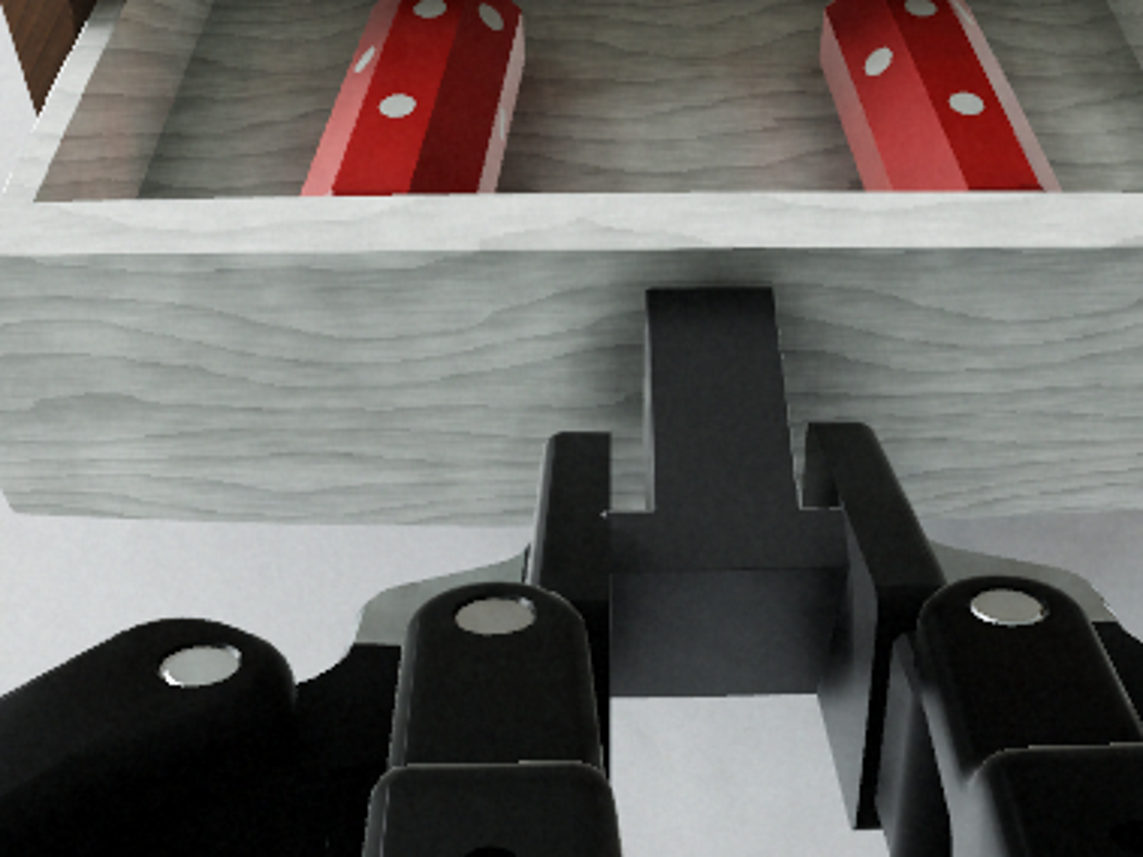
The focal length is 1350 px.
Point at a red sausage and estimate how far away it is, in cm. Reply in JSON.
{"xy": [927, 67], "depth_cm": 17.0}
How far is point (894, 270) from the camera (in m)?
0.12
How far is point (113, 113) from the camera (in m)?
0.18
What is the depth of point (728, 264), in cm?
12.3
